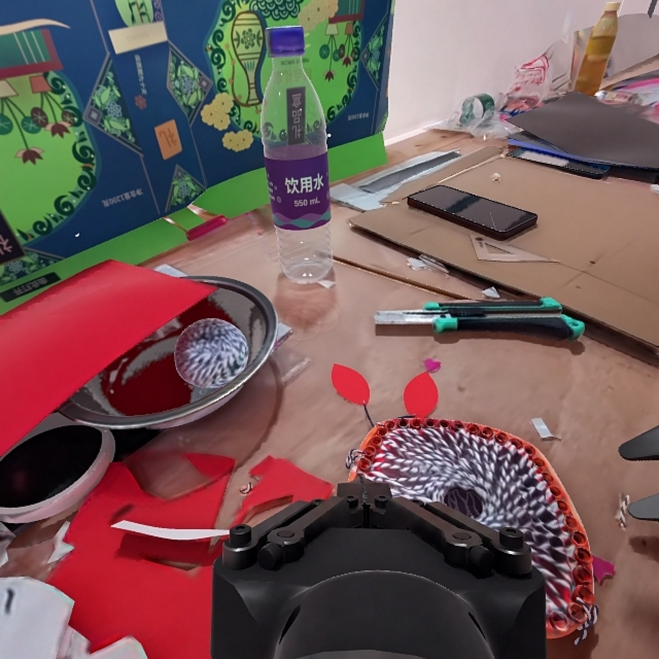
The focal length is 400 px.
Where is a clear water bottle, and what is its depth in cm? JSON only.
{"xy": [297, 122], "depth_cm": 34.6}
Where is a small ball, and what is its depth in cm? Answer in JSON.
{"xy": [220, 352], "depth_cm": 28.3}
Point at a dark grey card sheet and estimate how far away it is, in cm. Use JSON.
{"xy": [590, 126], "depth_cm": 78.9}
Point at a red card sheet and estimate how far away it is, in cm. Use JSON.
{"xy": [36, 362], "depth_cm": 28.4}
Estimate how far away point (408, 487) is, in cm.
23.0
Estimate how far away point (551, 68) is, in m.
1.198
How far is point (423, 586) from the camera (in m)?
0.085
